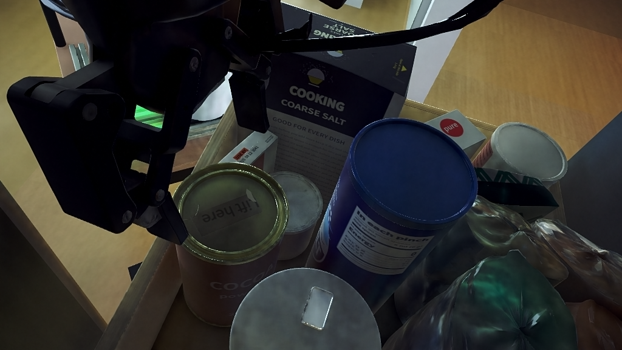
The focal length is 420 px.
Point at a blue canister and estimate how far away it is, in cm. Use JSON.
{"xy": [380, 246], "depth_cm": 23.5}
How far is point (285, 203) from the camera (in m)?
0.284
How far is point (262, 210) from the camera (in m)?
0.281
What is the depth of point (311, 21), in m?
0.193
